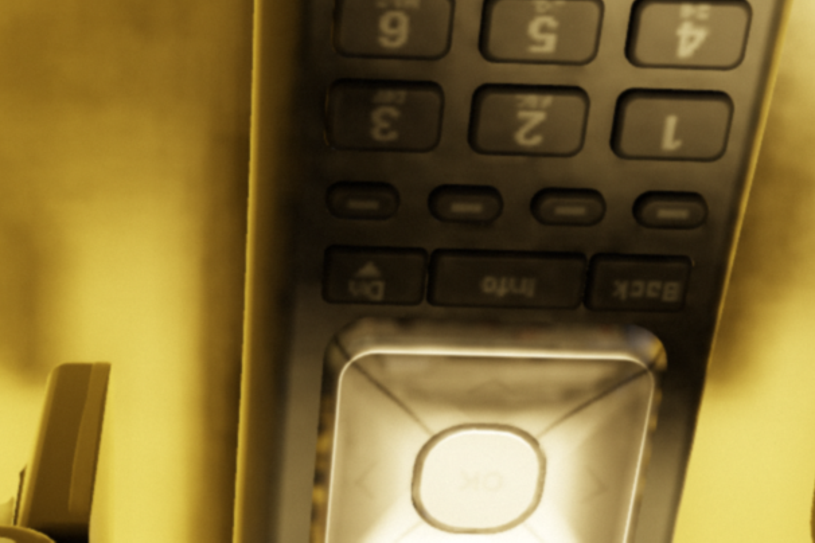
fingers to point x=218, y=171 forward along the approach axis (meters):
0.007
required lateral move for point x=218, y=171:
left
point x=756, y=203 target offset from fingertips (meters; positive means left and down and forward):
[-0.035, -0.022, 0.007]
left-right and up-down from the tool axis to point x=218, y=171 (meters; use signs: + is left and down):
[0.027, -0.026]
